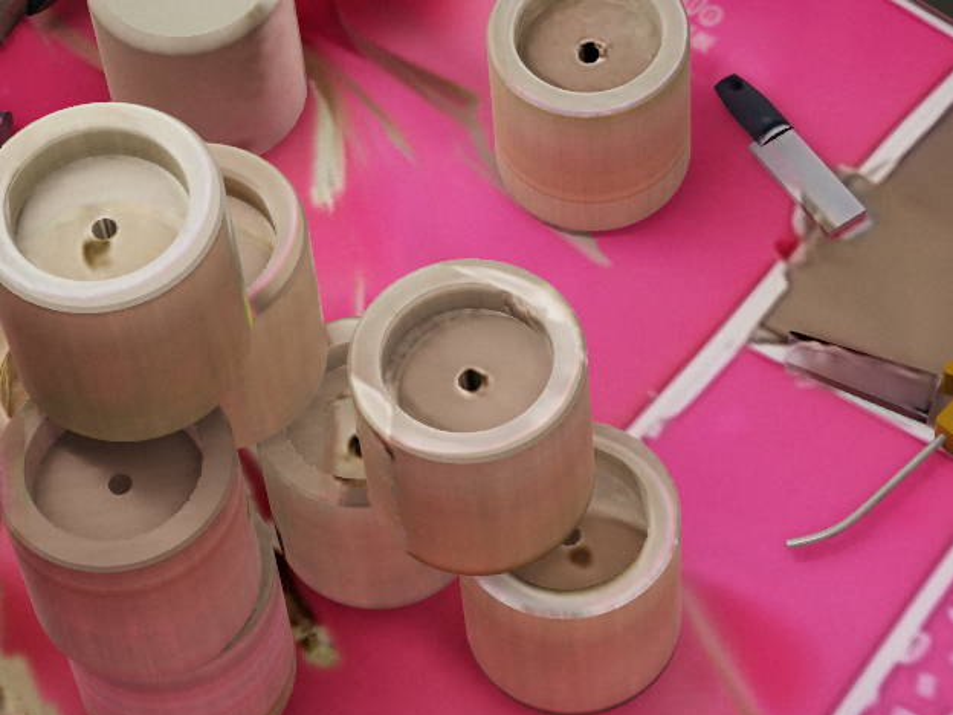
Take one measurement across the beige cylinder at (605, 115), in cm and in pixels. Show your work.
Real size ≈ 12.0 cm
Endpoints: (493, 115), (689, 115)
Apparent size = 689 - 493 = 196 px
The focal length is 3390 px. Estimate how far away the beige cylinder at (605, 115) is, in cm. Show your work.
Distance = focal length * real size / apparent size = 3390 * 12.0 / 196 = 207.6 cm
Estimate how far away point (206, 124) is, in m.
2.111
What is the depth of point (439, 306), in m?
1.805
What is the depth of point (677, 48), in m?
2.035
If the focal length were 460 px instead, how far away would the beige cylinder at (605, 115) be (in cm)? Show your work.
Distance = focal length * real size / apparent size = 460 * 12.0 / 196 = 28.2 cm
